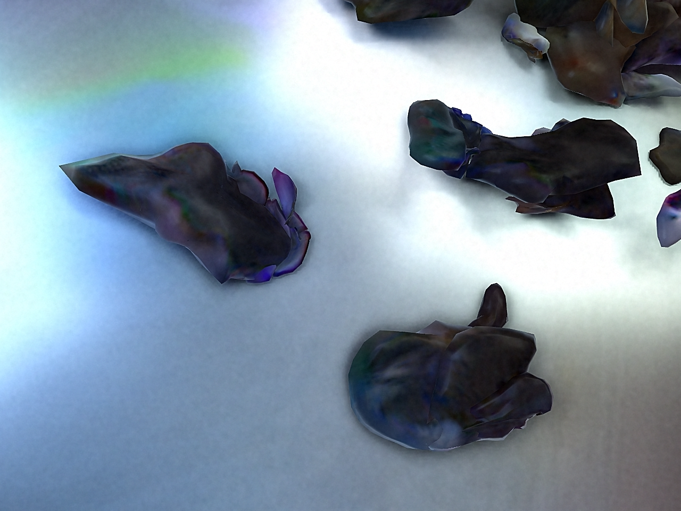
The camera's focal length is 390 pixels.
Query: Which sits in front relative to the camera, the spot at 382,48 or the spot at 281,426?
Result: spot at 281,426
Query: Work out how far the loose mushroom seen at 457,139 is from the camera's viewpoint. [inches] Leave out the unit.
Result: 5.5
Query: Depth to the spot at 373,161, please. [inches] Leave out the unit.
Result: 6.3
